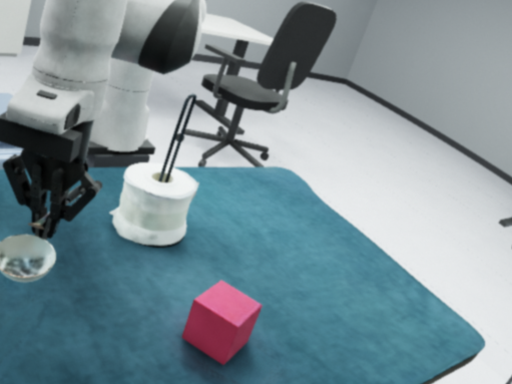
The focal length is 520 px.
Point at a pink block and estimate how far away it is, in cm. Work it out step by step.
Location: (231, 309)
Edges: (202, 350), (239, 290)
Size in the image = √((239 - 202)² + (350 - 290)²) = 70 px
True size ≈ 9.8 cm
Depth = focal length · true size / size in the image = 520 · 9.8 / 70 = 72.8 cm
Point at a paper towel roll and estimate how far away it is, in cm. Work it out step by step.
Location: (140, 204)
Edges: (121, 195), (187, 213)
Size in the image = √((187 - 121)² + (213 - 195)²) = 68 px
True size ≈ 12.0 cm
Depth = focal length · true size / size in the image = 520 · 12.0 / 68 = 91.8 cm
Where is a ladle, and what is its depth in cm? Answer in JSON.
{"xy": [35, 257], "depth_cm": 57.3}
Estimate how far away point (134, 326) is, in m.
0.703
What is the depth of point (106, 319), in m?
0.695
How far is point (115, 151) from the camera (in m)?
1.144
